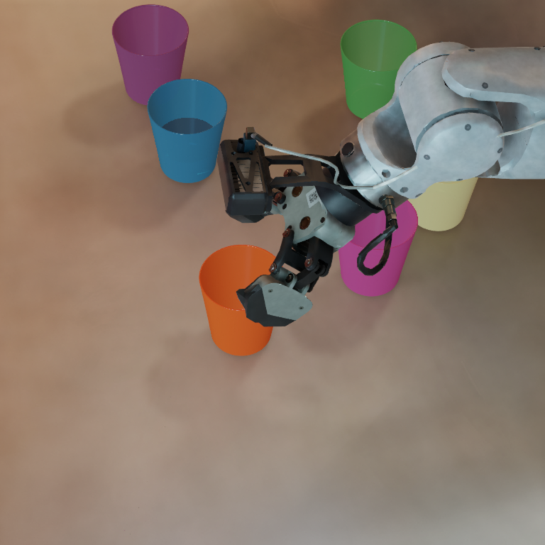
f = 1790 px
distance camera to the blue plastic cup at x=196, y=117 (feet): 6
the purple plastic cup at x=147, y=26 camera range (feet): 6
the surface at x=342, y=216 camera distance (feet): 5
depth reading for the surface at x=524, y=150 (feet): 5
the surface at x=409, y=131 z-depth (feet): 5
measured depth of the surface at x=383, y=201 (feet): 5
